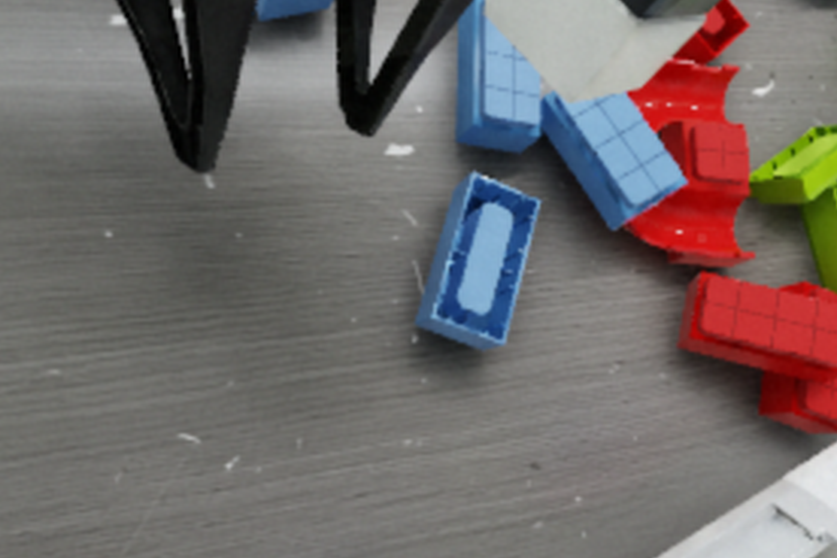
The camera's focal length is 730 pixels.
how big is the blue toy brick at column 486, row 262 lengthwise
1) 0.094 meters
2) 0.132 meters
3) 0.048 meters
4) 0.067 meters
4) 0.067 meters
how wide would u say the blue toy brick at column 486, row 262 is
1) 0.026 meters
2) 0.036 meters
2) 0.036 meters
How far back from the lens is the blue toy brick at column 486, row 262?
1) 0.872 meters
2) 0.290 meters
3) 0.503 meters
2) 0.290 meters
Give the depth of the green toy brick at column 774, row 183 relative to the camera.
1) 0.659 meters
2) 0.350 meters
2) 0.350 meters
